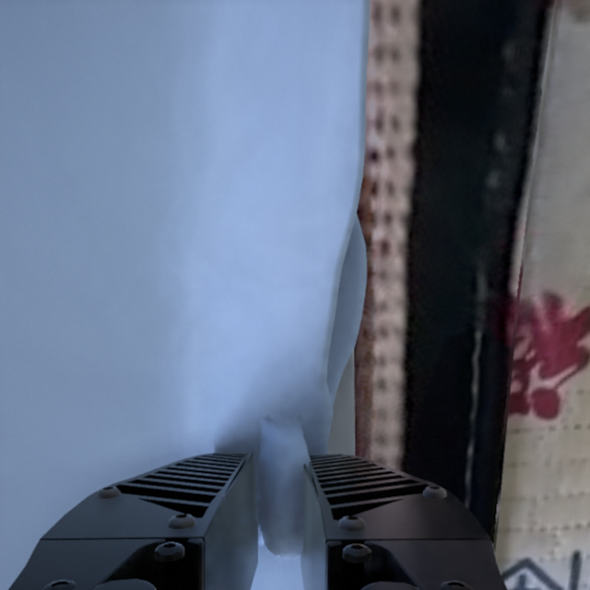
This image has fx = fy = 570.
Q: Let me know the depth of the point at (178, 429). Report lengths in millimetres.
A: 128 millimetres.
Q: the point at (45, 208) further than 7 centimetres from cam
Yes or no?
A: Yes.
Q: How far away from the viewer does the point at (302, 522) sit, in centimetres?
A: 11.8 centimetres.
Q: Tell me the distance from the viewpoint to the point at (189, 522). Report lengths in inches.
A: 3.1 inches.
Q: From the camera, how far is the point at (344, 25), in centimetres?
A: 10.0 centimetres.
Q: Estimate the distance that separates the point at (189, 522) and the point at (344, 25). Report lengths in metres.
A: 0.085 metres.
